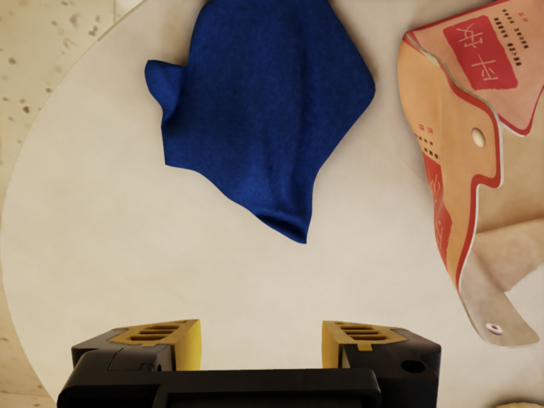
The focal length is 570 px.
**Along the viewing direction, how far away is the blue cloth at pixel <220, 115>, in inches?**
approx. 15.1in

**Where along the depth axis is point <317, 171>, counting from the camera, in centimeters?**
approx. 41.9cm

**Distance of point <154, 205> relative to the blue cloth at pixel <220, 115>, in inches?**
approx. 4.7in

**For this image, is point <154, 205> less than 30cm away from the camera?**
no

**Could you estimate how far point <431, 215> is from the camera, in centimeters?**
approx. 47.2cm

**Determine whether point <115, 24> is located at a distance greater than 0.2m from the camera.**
yes

